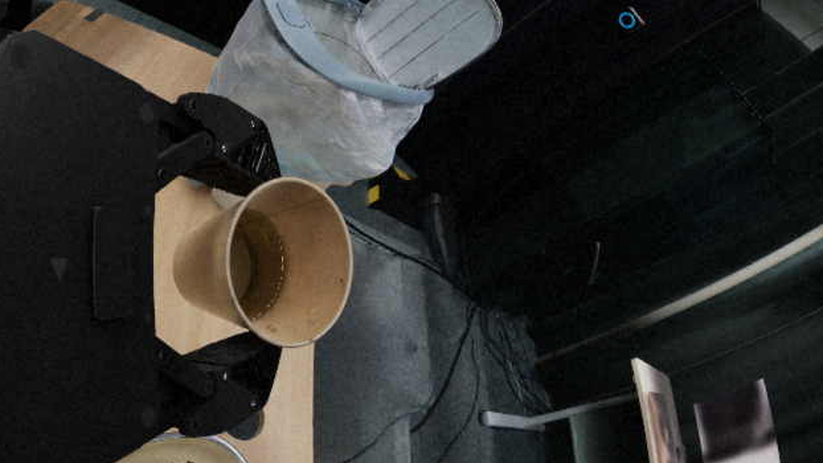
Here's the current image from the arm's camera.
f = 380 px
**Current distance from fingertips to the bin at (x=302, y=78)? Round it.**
About 18 centimetres

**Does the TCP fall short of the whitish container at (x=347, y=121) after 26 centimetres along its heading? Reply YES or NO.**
NO

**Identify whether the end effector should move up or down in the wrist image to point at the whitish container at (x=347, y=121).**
Up

